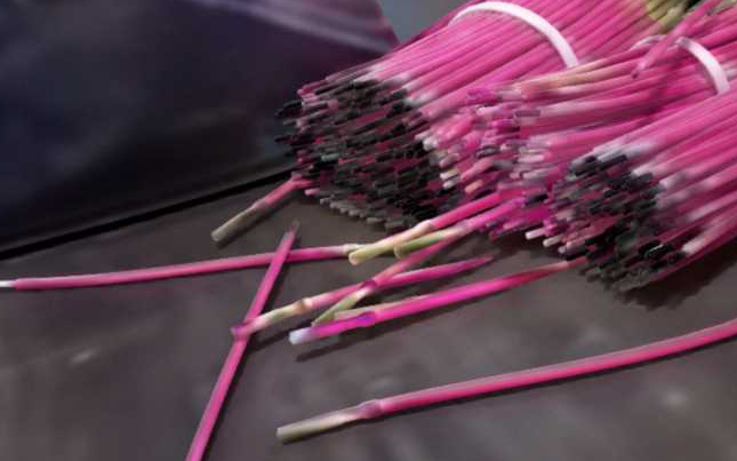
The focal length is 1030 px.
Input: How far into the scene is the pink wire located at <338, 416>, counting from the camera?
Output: Approx. 15.9 centimetres
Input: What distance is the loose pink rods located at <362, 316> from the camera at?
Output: Approx. 17.9 centimetres
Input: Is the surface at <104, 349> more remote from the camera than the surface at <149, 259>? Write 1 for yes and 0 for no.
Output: 0
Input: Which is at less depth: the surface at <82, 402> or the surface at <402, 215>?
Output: The surface at <82, 402>
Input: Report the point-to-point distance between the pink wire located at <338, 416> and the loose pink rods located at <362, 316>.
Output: Approx. 2.5 centimetres
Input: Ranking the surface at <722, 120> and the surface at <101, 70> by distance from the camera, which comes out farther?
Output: The surface at <101, 70>
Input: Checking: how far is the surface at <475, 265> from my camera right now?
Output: Approx. 19.9 centimetres
